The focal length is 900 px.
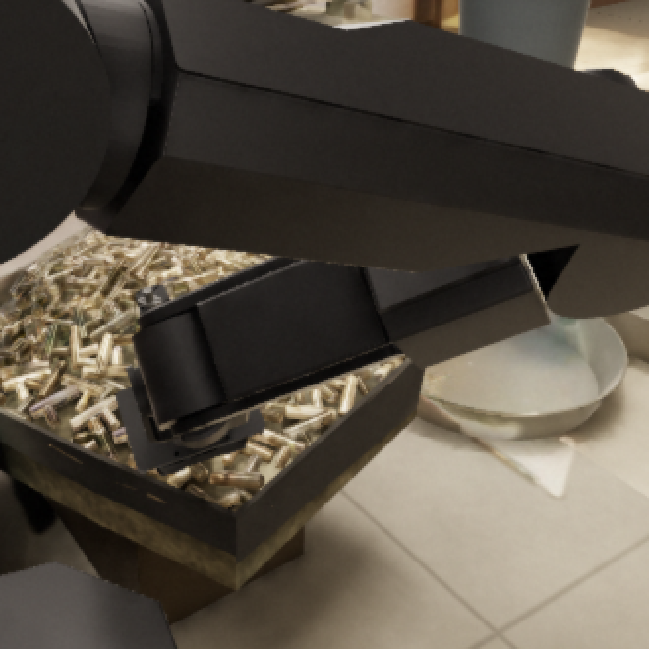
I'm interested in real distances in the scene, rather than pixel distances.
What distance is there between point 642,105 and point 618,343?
2.897ft

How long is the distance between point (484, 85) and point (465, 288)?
4.65 inches

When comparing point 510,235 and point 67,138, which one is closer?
point 67,138

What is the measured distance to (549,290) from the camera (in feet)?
1.551

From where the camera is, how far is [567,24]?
203.7 cm

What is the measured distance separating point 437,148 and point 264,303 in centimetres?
18.8

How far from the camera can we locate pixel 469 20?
2089 millimetres

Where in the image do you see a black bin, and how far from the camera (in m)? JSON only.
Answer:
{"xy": [246, 520], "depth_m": 0.726}

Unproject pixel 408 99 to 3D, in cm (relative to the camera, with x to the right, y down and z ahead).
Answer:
(3.2, -8.8, 35.0)

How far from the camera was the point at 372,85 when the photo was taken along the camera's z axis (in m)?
0.341

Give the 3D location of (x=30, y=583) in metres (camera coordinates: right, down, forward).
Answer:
(-0.208, 0.182, 0.633)

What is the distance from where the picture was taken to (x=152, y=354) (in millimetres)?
537

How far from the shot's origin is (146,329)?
1.763 ft

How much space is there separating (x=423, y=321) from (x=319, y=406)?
0.357 metres

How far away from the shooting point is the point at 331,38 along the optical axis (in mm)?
341

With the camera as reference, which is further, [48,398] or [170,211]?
[48,398]

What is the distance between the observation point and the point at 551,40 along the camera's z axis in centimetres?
204.4

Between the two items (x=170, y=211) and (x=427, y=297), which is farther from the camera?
(x=427, y=297)
